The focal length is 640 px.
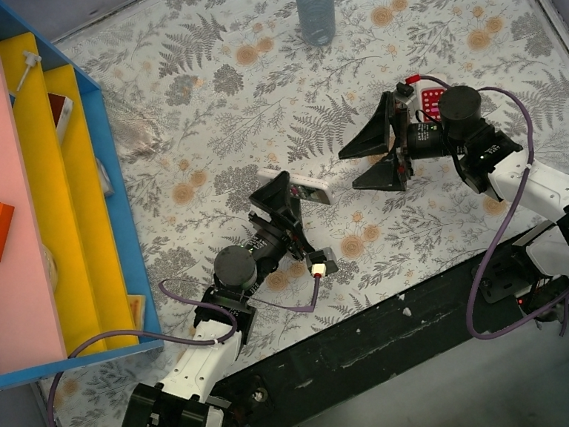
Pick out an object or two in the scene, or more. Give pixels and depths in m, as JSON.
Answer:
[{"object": "translucent bottle", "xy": [312, 25], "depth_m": 1.105}, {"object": "white remote control", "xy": [305, 190], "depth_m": 1.031}]

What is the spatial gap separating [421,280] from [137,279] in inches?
20.03

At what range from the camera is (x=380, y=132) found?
97.2 centimetres

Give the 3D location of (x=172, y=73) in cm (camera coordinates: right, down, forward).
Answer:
(-21.4, -26.6, 122.4)

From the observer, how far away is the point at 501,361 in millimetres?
1100

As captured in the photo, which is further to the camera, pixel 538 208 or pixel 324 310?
pixel 324 310

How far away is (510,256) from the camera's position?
1.110 metres

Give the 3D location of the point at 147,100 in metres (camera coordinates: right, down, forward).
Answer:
(-0.260, -0.215, 1.222)

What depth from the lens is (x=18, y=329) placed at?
76.8 centimetres

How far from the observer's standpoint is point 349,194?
1160 millimetres

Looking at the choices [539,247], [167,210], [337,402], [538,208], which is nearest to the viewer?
[538,208]

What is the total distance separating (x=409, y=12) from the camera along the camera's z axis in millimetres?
1194

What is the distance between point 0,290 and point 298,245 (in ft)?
1.376

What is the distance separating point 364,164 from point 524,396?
481 mm

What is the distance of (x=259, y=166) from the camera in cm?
118.3

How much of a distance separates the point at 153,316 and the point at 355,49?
2.012 feet

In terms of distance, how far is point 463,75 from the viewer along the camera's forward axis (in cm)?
116.8

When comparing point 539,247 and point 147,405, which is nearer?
point 147,405
